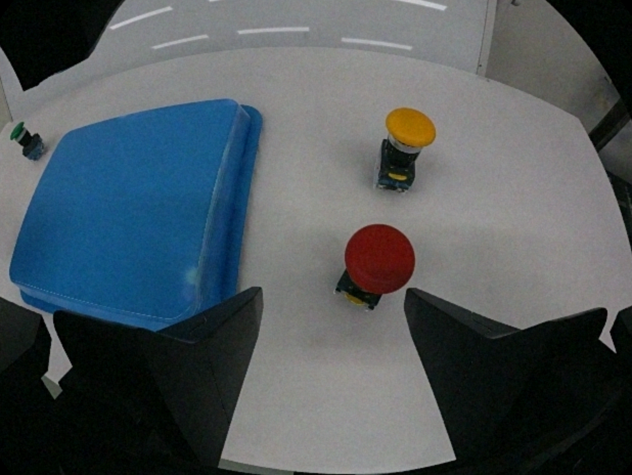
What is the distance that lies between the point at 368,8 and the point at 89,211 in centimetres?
45.5

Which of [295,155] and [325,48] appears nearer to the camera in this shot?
[295,155]

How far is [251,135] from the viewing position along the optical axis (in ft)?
0.865

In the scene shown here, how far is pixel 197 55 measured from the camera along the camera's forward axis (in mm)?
348

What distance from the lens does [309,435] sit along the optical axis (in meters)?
0.165

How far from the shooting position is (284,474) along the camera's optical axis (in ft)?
2.323

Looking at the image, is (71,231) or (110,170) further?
(110,170)

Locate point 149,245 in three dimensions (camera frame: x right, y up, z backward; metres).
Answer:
(-0.133, -0.006, -0.184)

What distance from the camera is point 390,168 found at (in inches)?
8.07

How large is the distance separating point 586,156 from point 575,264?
258mm

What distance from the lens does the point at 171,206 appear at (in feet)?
0.647

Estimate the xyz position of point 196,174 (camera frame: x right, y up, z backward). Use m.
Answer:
(-0.103, 0.054, -0.209)

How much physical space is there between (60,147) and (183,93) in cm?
20.2

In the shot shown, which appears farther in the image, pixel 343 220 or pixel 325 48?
pixel 325 48

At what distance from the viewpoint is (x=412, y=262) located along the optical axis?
0.134 metres

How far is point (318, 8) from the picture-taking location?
0.987 feet

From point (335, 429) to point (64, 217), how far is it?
1.089 feet

